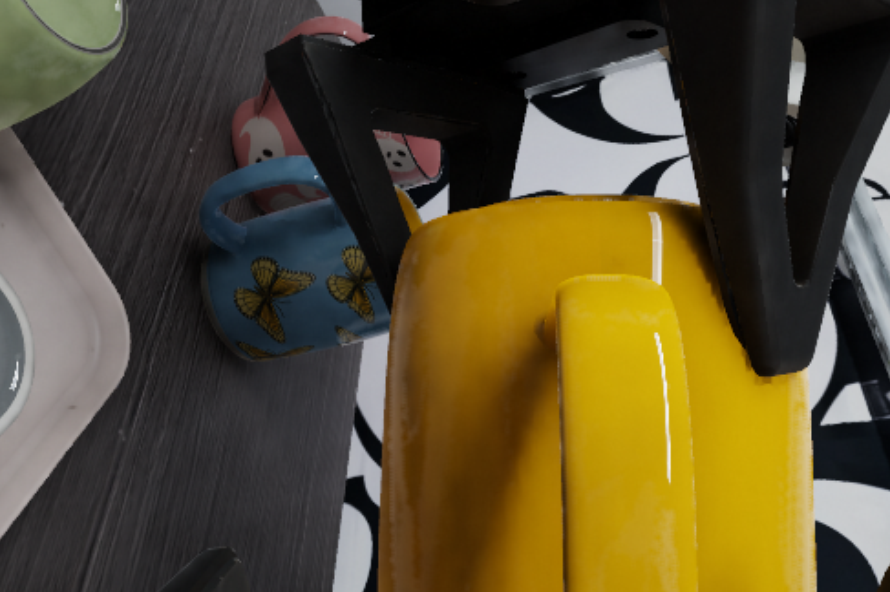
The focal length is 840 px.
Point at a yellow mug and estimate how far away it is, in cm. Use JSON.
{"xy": [627, 585], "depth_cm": 8.9}
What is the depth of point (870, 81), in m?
0.145
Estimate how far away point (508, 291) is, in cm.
13.4
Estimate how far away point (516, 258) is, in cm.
13.5
